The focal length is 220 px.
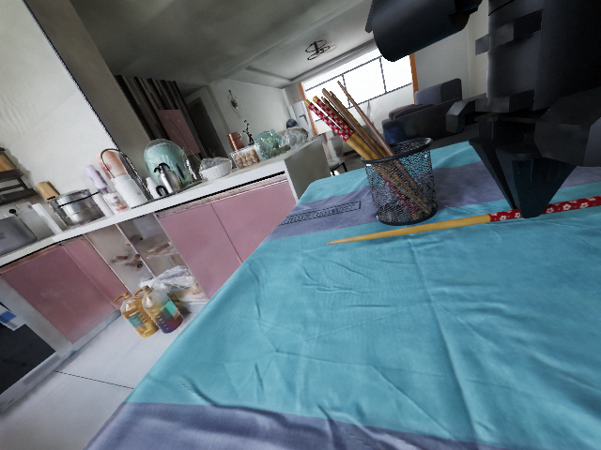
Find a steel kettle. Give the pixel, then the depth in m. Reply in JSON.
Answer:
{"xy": [174, 182], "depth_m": 1.260}

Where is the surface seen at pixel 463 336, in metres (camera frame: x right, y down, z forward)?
(0.113, 0.077, 0.152)

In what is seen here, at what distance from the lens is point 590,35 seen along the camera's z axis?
0.122m

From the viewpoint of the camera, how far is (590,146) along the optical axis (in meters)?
0.098

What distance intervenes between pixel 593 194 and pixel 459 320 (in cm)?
23.6

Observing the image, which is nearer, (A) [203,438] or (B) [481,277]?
(A) [203,438]

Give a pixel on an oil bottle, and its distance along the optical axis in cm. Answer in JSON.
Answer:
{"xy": [158, 306], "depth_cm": 140.8}

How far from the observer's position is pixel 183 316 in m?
1.624

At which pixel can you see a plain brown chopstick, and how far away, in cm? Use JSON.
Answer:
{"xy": [324, 90], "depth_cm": 34.2}

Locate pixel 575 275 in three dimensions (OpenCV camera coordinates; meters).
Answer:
(0.206, 0.038, 0.165)

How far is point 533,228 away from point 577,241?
0.033m

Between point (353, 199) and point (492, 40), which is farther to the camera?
point (353, 199)

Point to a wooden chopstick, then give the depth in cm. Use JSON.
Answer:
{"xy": [511, 215], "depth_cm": 19.5}

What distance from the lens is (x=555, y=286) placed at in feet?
0.533

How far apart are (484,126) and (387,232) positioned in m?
0.125

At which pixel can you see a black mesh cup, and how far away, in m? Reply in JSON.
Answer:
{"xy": [400, 222], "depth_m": 0.304}

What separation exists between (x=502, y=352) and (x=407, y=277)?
0.089m

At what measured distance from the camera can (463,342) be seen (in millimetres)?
149

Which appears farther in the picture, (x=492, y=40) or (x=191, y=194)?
(x=191, y=194)

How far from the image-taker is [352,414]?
5.27 inches

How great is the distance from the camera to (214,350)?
21.5 cm

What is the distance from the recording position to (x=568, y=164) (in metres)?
0.155
